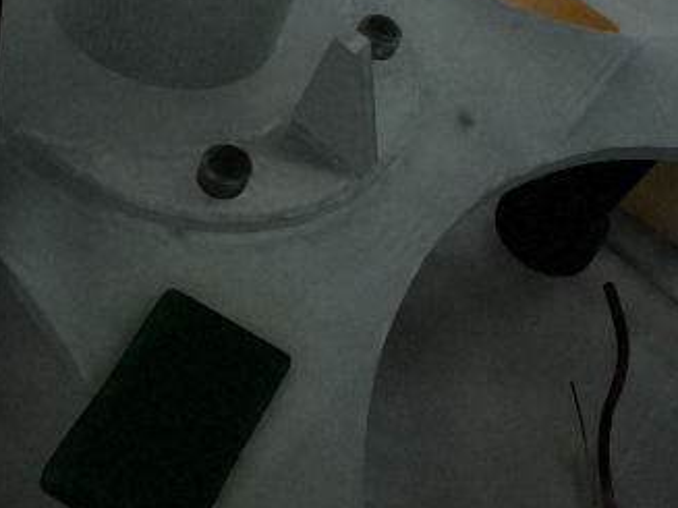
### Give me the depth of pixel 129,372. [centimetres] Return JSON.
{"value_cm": 40.5}

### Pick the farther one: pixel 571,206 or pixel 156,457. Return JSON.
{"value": "pixel 571,206"}

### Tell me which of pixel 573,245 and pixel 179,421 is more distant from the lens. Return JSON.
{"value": "pixel 573,245"}

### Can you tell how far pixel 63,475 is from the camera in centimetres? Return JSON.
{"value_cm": 37.6}

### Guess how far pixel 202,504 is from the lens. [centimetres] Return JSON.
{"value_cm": 38.7}

